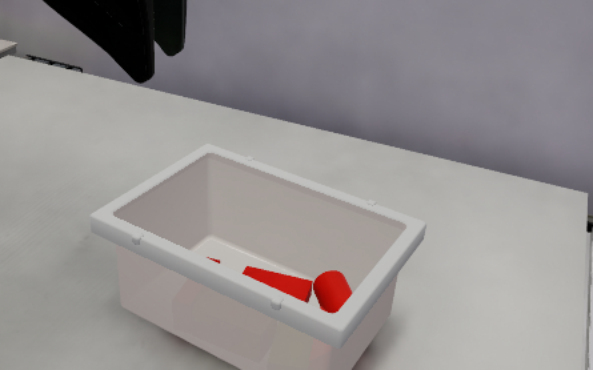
**Question:** Out of the point at <76, 368> and the point at <304, 35>, which is closer in?
**Answer:** point at <76, 368>

**Question:** Compare the point at <107, 112> with the point at <97, 272>: which one is closer to the camera?
**Answer:** point at <97, 272>

**Question:** Quick one: depth of the point at <143, 167>, in mm? Number only.
**Answer:** 615

**Question:** What distance is there between the point at <217, 96> and the point at <76, 368>, in mm? Number only.
**Answer:** 469

**Question:** Would you say the point at <439, 173> lies more than 500 millimeters from where the camera is? (Y/N)
**Answer:** Y

**Question:** What is the depth value of the point at <217, 96>, in mm? Number only.
**Answer:** 811

**Question:** Judging from the image, how far is the point at <439, 173> from the point at <143, 167>, in mm? Number only.
**Answer:** 288

